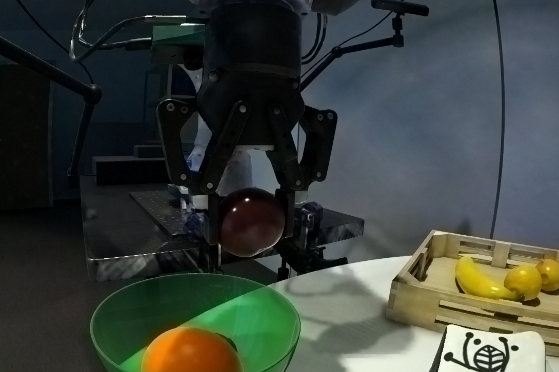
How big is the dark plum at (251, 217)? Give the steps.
True span ~ 5.1 cm
Edge pixels: (251, 256), (252, 187)
Span in pixels = sqrt((252 - 251)**2 + (256 - 187)**2) = 69 px
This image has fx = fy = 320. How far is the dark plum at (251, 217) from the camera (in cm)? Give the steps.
Distance = focal length * true span / span in pixels = 320 * 5.1 / 69 = 23.7 cm
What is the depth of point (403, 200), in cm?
134.7
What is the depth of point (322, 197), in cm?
181.0
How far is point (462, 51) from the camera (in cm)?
102.8
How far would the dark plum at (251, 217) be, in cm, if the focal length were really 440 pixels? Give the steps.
Distance = focal length * true span / span in pixels = 440 * 5.1 / 69 = 32.5 cm
